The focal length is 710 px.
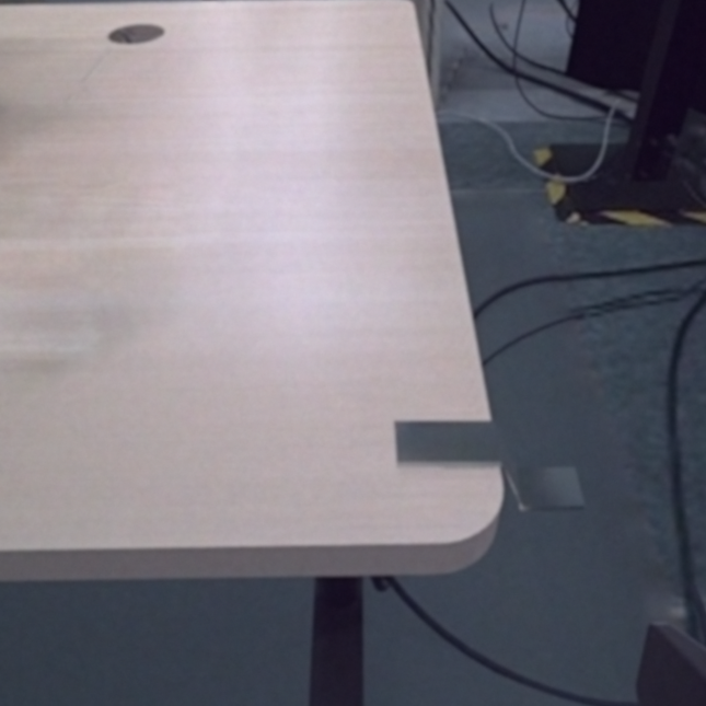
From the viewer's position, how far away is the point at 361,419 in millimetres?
292

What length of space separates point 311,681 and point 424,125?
24.02 inches

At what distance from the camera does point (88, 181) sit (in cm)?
44.1

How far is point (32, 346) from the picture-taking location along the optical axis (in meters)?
0.33

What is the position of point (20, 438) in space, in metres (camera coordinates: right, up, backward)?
(-0.136, -0.035, -0.290)

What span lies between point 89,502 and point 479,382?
0.17m

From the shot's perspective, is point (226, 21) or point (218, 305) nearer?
point (218, 305)

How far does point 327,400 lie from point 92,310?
133 millimetres

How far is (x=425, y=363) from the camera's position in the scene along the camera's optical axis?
1.035 feet

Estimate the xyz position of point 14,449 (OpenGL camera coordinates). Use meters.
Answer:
(-0.136, -0.039, -0.286)

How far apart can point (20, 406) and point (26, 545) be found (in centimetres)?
7.2

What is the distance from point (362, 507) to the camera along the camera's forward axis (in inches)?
10.27

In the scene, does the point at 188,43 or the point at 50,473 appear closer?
the point at 50,473

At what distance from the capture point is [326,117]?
1.635 feet

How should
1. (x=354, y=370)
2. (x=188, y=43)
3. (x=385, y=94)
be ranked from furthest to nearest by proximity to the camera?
1. (x=188, y=43)
2. (x=385, y=94)
3. (x=354, y=370)

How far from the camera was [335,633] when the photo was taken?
824 millimetres

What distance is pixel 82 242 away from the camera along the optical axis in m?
0.39

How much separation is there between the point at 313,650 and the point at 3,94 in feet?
2.10

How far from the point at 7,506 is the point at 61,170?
261 millimetres

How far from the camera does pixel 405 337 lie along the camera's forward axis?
328mm

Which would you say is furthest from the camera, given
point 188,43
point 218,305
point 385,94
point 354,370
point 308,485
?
point 188,43

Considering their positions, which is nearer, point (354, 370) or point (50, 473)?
point (50, 473)

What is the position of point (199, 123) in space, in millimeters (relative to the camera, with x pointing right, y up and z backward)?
(-107, 161, -497)
